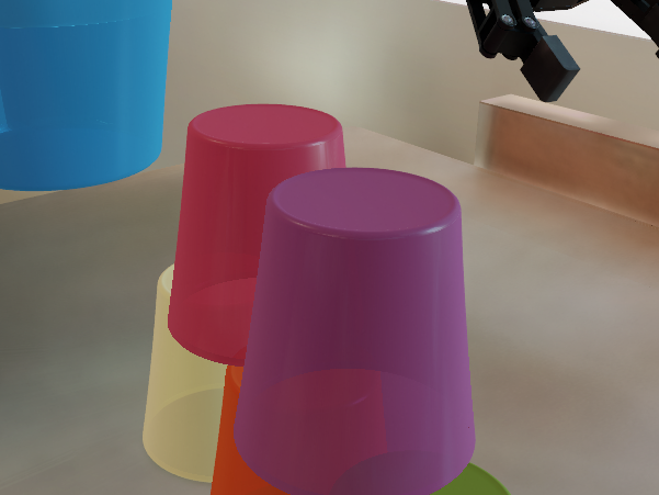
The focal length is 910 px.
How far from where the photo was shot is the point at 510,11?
352 mm

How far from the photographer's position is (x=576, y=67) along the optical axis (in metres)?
0.345

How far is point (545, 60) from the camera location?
0.349 m

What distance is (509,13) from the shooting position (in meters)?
0.351

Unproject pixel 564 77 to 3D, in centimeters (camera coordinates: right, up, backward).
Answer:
(8.9, 6.4, -34.5)

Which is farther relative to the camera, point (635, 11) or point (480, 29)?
point (635, 11)

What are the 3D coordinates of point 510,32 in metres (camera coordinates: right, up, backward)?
(0.070, 0.083, -0.351)

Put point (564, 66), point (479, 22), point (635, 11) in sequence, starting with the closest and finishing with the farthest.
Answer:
point (564, 66) < point (479, 22) < point (635, 11)

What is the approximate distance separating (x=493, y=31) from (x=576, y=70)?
35mm

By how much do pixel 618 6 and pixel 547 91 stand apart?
88 mm

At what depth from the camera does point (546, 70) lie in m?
0.350

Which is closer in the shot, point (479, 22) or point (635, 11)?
point (479, 22)

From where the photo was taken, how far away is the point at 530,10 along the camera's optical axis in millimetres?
356

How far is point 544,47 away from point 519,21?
17 mm

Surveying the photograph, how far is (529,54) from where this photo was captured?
357mm

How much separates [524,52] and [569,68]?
0.023m

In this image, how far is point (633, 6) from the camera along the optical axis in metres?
0.405
